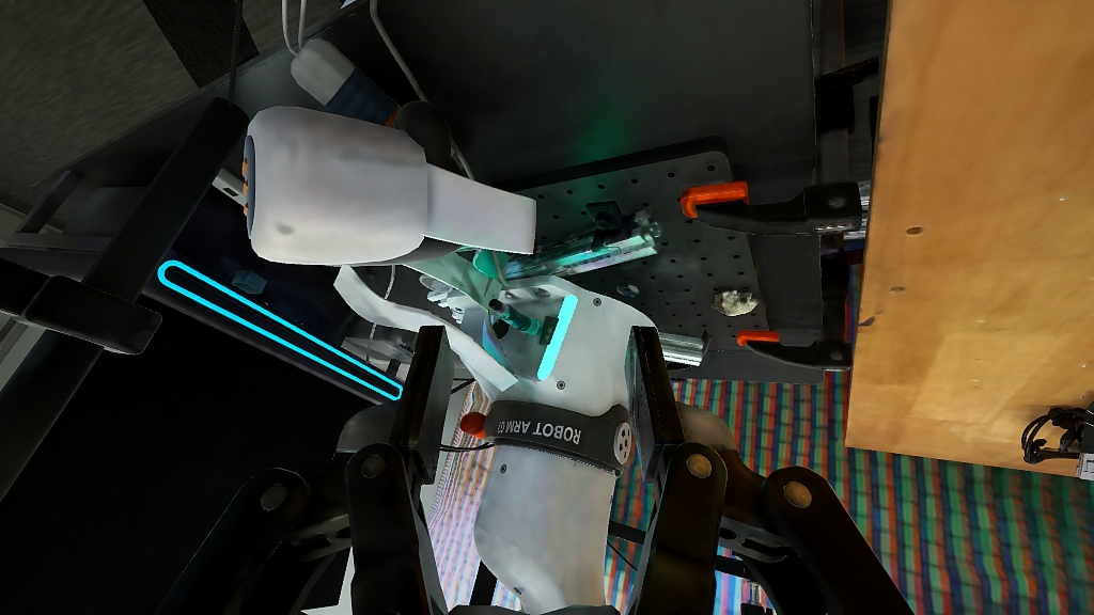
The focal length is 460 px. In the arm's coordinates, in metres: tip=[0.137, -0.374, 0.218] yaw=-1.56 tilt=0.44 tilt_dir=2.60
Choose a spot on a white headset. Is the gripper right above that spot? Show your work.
White headset: pixel (306, 185)
Going straight down, the gripper lands: above the picture
Error right in the picture: about -0.136 m
Error up in the picture: about -0.050 m
Picture right, in the arm's axes = (cos(yaw), sin(yaw)) = (cos(-1.56), sin(-1.56)) = (0.011, -1.000)
Picture up, in the arm's axes = (-sin(yaw), cos(yaw)) = (1.000, 0.011)
Move = error right * picture right + error up * picture up = -0.136 * (0.011, -1.000) + (-0.050) * (1.000, 0.011) = (-0.051, 0.135) m
Target = tip + move = (0.137, -0.374) + (-0.051, 0.135) = (0.086, -0.239) m
Length of the move = sqrt((-0.051)^2 + 0.135^2) = 0.144 m
Lined up (within 0.02 m)? 0.144 >= 0.02, so no
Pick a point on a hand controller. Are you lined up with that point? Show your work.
Hand controller: pixel (342, 80)
Going straight down, the gripper lands: above the picture
Error right in the picture: about -0.167 m
Error up in the picture: about -0.071 m
Picture right, in the arm's axes = (cos(yaw), sin(yaw)) = (cos(-1.56), sin(-1.56)) = (0.011, -1.000)
Picture up, in the arm's axes = (-sin(yaw), cos(yaw)) = (1.000, 0.011)
Move = error right * picture right + error up * picture up = -0.167 * (0.011, -1.000) + (-0.071) * (1.000, 0.011) = (-0.073, 0.166) m
Target = tip + move = (0.137, -0.374) + (-0.073, 0.166) = (0.064, -0.208) m
Length of the move = sqrt((-0.073)^2 + 0.166^2) = 0.181 m
Lined up (within 0.02 m)? 0.181 >= 0.02, so no
